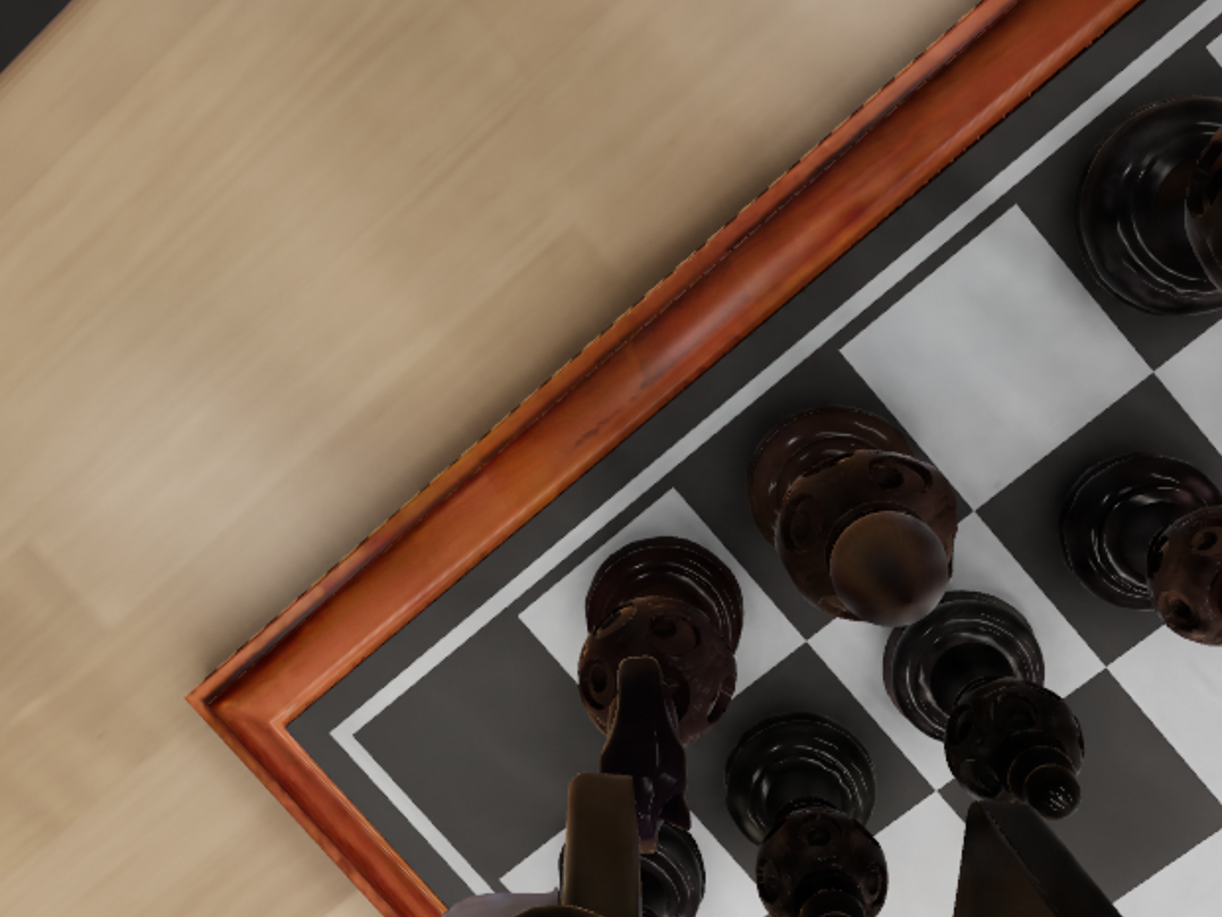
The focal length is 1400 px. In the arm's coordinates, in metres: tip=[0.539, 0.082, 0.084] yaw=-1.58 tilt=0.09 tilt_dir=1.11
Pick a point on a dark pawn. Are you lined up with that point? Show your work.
Dark pawn: pixel (818, 821)
Where the gripper would land: (746, 622)
Gap right in the picture ≈ 0.012 m
Gap up in the picture ≈ -0.021 m
Picture right, in the arm's axes = (cos(yaw), sin(yaw)) = (cos(-1.58), sin(-1.58)) = (-0.009, -1.000)
Picture up, in the arm's axes = (-sin(yaw), cos(yaw)) = (1.000, -0.009)
Move = gap right × picture right + gap up × picture up = 0.012 × (-0.009, -1.000) + (-0.021) × (1.000, -0.009) = (-0.021, -0.012) m
New position = tip + move = (0.539, 0.082) + (-0.021, -0.012) = (0.518, 0.070) m
Distance to move = √((-0.021)² + (-0.012)²) = 0.024 m
Lined up (within 0.02 m)? 0.024 ≥ 0.02, so no
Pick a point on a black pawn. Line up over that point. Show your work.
Black pawn: pixel (1002, 738)
Where the gripper would land: (746, 622)
Gap right in the picture ≈ 0.037 m
Gap up in the picture ≈ -0.001 m
Picture right, in the arm's axes = (cos(yaw), sin(yaw)) = (cos(-1.58), sin(-1.58)) = (-0.009, -1.000)
Picture up, in the arm's axes = (-sin(yaw), cos(yaw)) = (1.000, -0.009)
Move = gap right × picture right + gap up × picture up = 0.037 × (-0.009, -1.000) + (-0.001) × (1.000, -0.009) = (-0.001, -0.037) m
New position = tip + move = (0.539, 0.082) + (-0.001, -0.037) = (0.538, 0.045) m
Distance to move = √((-0.001)² + (-0.037)²) = 0.037 m
Lined up before the move (within 0.02 m)? 0.037 ≥ 0.02, so no
